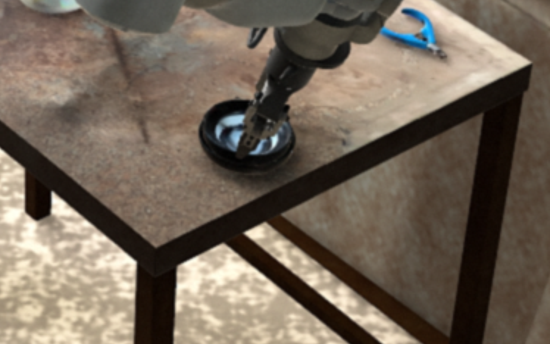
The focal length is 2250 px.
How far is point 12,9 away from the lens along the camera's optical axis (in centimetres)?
265.4

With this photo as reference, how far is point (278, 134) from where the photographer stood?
246.4cm

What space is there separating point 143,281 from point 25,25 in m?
0.41

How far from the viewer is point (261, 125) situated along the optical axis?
2345 mm

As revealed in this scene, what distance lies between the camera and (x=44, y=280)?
3.54 metres

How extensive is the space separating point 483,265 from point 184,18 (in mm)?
502

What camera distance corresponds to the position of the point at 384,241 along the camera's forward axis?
353.2 cm

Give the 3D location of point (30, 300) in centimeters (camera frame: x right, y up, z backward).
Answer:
(-38.2, -20.1, -349.8)

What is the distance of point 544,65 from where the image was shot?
3.20 m

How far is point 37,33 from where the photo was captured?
2618 mm

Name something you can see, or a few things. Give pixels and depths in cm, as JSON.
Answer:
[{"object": "round black dish", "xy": [272, 165], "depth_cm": 243.0}, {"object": "blue pliers", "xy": [430, 33], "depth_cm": 267.5}]

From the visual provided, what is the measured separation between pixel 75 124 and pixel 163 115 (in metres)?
0.10

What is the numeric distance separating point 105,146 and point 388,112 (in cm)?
33.3

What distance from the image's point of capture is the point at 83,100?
99.15 inches

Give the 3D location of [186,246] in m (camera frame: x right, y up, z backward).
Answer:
(-0.094, -0.078, -2.367)
